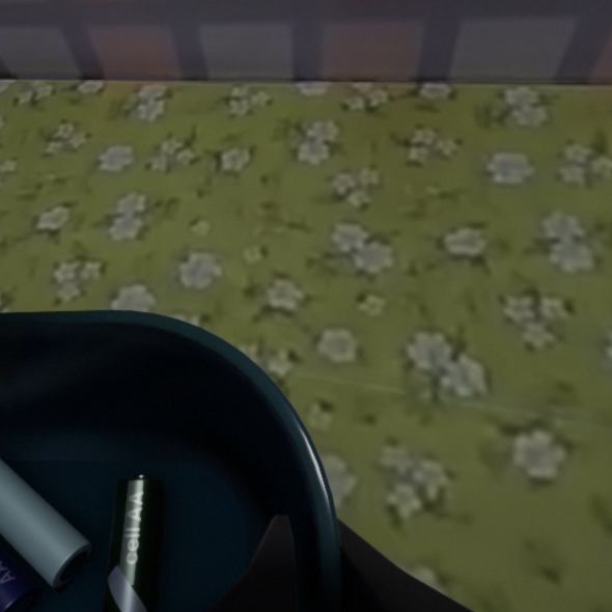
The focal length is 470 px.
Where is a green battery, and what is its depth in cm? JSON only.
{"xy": [123, 571], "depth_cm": 12.6}
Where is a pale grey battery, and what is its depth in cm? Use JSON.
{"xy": [17, 504], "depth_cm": 13.8}
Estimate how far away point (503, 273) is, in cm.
22.0
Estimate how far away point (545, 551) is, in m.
0.166
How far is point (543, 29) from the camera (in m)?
0.253
